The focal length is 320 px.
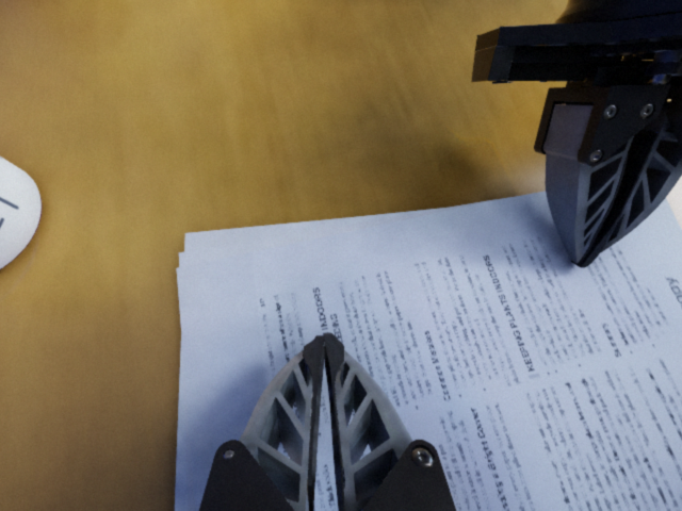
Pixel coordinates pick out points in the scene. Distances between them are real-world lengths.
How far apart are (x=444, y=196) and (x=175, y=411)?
0.20 meters

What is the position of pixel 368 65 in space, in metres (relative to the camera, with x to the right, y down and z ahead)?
(0.019, -0.140, 0.238)

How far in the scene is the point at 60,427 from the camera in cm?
15.6

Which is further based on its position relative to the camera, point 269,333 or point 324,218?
point 324,218

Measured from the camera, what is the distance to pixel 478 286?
0.19 meters

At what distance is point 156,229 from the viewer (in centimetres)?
19.1

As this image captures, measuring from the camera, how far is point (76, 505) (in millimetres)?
146

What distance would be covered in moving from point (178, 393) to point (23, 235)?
13.0 cm

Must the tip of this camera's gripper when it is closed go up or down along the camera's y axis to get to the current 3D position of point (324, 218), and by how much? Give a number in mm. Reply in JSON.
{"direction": "up", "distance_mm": 66}

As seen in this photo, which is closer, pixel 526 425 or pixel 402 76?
pixel 526 425

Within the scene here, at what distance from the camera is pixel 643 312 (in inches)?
7.37

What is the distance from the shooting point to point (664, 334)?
0.603ft

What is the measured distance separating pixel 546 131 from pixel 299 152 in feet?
0.46

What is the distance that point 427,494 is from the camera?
7.5cm

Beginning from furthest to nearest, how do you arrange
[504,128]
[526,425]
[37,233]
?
[504,128] > [37,233] > [526,425]

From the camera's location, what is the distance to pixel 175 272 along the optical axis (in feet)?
0.60

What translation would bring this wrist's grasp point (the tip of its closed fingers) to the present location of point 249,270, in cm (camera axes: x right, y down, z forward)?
(-4.5, -3.4, 3.6)

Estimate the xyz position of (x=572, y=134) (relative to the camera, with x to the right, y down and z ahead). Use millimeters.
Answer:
(106, -56, 154)

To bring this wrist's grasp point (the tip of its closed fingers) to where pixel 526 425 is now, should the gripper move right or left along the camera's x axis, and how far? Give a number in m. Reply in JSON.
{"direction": "right", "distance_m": 0.100}

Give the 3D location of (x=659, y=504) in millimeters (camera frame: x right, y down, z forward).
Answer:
(148, 116, 158)

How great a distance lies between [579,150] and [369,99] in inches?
5.24

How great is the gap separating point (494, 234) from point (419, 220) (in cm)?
4.5

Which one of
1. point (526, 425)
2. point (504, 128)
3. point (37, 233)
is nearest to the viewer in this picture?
point (526, 425)

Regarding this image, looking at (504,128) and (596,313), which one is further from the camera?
(504,128)

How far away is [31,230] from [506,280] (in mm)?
279

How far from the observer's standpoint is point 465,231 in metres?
0.20

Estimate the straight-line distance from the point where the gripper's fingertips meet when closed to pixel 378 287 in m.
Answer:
0.05
